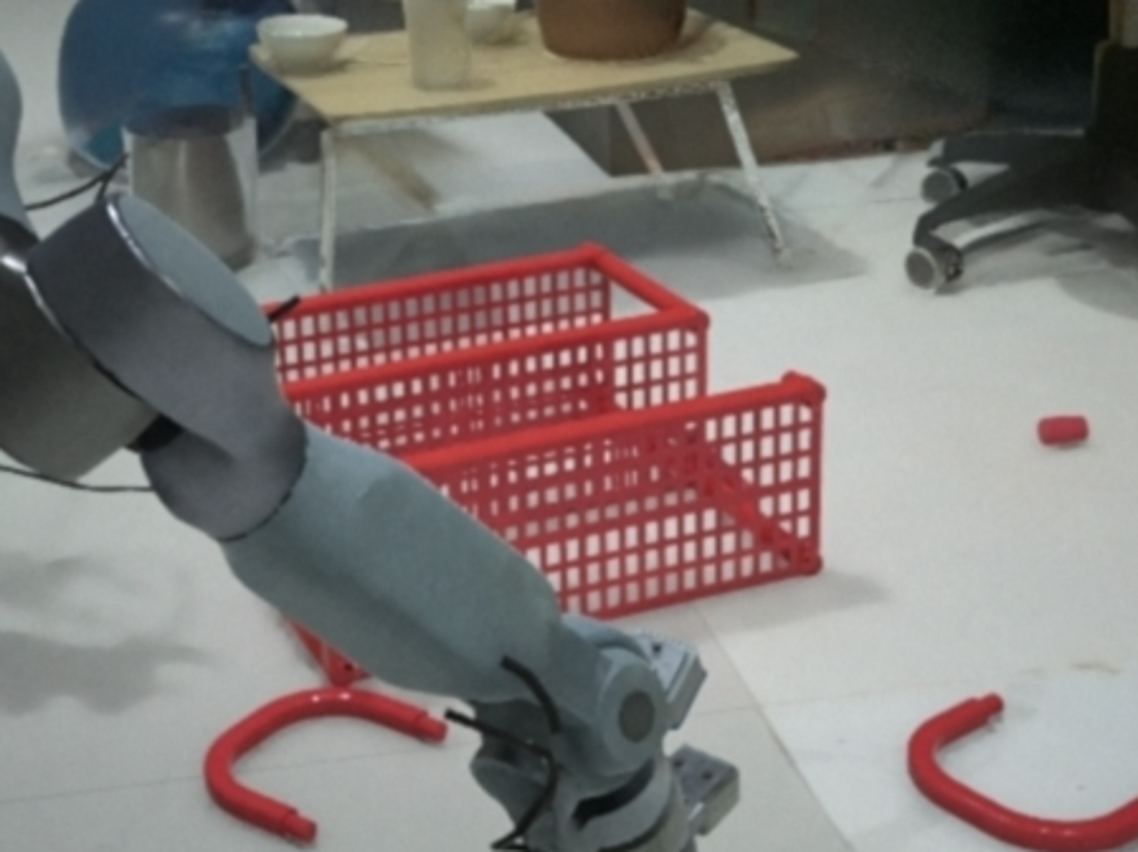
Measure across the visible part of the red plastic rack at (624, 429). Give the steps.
Real span ≈ 51.2 cm
Edges: (356, 289), (817, 575)
Span in pixels = sqrt((817 - 356)^2 + (575 - 289)^2) = 543 px
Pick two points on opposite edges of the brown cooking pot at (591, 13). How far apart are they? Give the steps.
Real span ≈ 17.6 cm
Edges: (534, 7), (686, 7)
Span in pixels = 686 - 534 = 152 px
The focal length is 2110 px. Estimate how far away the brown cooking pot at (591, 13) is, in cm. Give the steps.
Distance from the camera = focal length * real span / span in pixels = 2110 * 17.6 / 152 = 244.3 cm
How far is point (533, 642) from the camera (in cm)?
103.1
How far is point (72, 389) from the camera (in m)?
0.88
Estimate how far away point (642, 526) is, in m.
1.74
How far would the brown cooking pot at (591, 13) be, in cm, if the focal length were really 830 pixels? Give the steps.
Distance from the camera = focal length * real span / span in pixels = 830 * 17.6 / 152 = 96.1 cm
